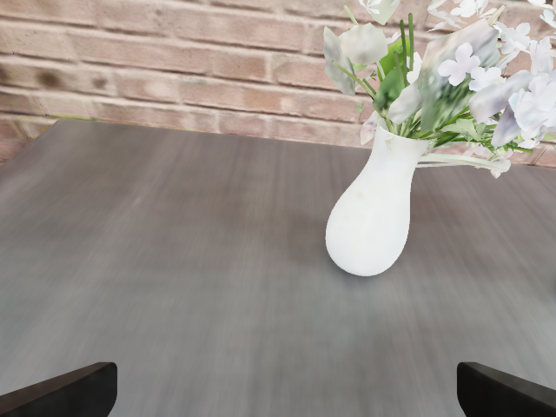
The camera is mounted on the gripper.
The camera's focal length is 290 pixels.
<question>If I'm looking through this camera, how far away is the white vase at (376, 237)?
[A] 61.7 cm
[B] 211.2 cm
[C] 33.4 cm
[D] 114.2 cm</question>
<answer>[C] 33.4 cm</answer>
<question>How distant is the artificial flowers at (447, 72) from the white vase at (376, 237)?
[A] 10.0 cm
[B] 19.1 cm
[C] 36.5 cm
[D] 5.2 cm</question>
<answer>[B] 19.1 cm</answer>
<question>How far is the artificial flowers at (447, 72) from me, looking through this camera?
[A] 30.5 cm
[B] 18.9 cm
[C] 11.7 cm
[D] 49.3 cm</question>
<answer>[B] 18.9 cm</answer>
